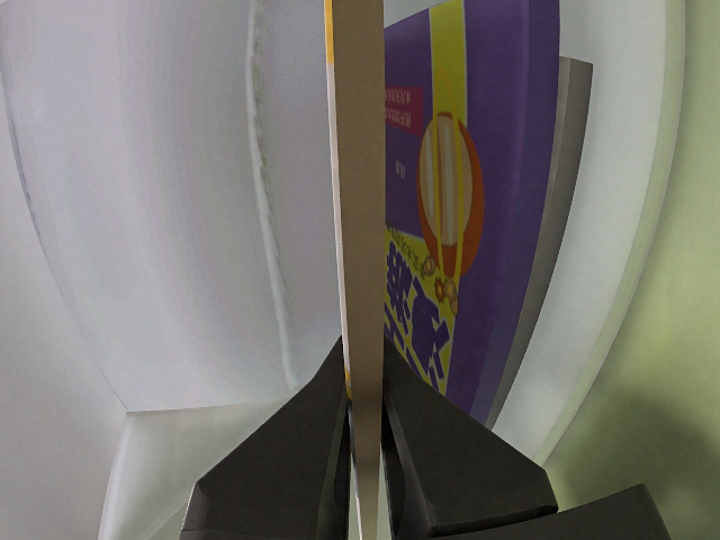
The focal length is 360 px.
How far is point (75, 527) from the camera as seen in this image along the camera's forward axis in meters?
0.151

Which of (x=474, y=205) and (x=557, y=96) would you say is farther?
(x=474, y=205)

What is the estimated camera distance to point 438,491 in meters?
0.041

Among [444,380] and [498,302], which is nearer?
[498,302]

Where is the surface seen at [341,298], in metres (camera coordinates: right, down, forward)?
(-0.003, 0.005, 0.063)

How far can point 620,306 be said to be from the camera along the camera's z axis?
62 mm

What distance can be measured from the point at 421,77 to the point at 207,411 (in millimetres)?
326

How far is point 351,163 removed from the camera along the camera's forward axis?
1.96 inches

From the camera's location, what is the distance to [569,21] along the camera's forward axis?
0.177ft

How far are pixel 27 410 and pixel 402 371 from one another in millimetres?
249

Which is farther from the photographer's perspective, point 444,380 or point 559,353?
point 444,380

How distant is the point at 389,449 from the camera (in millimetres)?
91

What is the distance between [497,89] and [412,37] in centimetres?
5.2

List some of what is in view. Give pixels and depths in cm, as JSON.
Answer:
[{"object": "yellow edged book", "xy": [357, 20], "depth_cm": 3.9}]

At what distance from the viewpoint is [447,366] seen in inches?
4.40

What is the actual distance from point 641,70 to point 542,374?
0.256ft

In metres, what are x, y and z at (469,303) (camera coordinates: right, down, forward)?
(0.029, 0.009, 0.091)

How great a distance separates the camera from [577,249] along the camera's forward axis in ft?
0.229
